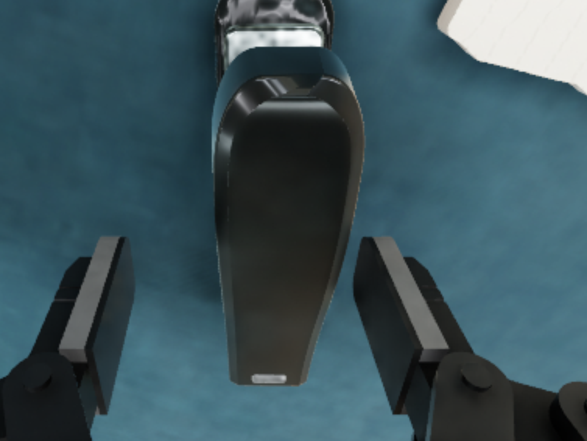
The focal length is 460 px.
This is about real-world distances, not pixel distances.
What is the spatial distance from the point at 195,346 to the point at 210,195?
78 mm

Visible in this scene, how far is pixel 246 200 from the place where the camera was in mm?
89

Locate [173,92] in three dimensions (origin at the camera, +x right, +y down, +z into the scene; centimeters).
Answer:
(-3.6, -3.8, 13.0)

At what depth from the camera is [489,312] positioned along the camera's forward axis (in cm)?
20.0

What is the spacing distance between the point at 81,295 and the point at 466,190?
4.89 inches

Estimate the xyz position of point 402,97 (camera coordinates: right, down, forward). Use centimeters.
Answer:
(3.0, -3.7, 14.0)

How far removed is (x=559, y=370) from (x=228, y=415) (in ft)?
0.483

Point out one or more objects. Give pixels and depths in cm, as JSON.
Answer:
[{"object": "black stapler", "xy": [287, 35], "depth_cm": 11.6}]

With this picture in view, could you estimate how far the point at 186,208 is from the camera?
0.510 ft

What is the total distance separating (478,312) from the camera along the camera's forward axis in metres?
0.199

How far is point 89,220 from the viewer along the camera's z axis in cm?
15.4

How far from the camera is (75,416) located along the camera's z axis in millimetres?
75

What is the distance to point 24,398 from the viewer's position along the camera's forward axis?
0.076 meters

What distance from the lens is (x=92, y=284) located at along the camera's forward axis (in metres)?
0.100
